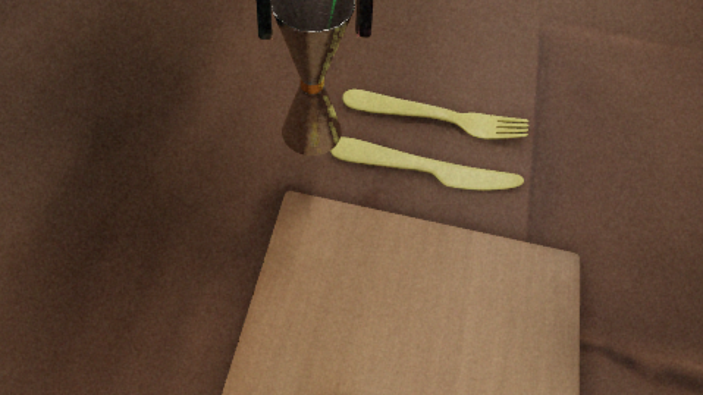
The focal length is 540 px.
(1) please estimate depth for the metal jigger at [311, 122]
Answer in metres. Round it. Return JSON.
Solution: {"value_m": 0.37}
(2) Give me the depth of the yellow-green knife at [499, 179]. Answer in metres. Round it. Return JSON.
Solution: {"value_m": 0.47}
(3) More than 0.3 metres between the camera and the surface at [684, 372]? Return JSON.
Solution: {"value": true}
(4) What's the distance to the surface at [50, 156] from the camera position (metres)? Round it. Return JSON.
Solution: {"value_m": 0.45}
